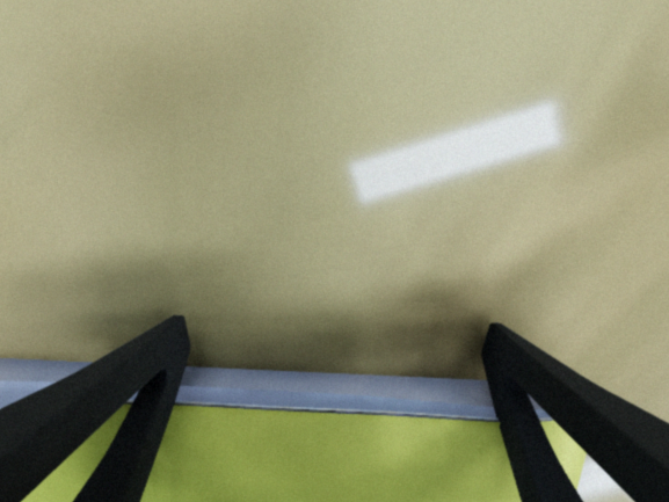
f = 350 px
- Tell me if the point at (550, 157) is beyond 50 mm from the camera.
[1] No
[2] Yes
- [2]
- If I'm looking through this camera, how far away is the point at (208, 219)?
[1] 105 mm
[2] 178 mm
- [1]
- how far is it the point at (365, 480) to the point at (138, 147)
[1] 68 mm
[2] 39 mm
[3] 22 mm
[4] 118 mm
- [4]
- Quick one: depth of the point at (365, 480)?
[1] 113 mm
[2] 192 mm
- [1]
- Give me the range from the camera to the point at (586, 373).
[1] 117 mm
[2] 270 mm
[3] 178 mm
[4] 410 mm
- [1]
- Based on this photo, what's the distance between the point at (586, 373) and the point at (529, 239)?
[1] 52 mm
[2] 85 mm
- [1]
